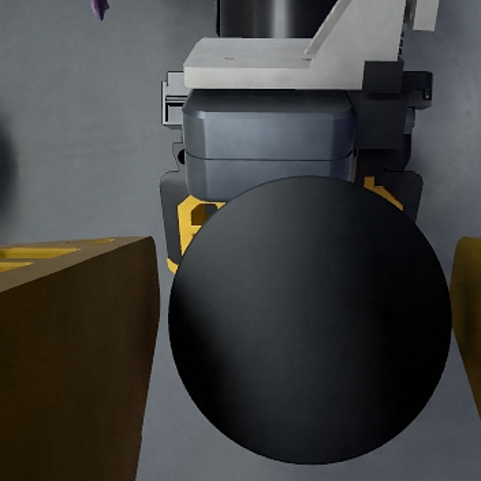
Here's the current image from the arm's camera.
For the black round tube cap at 323,342, the width is 4 cm.
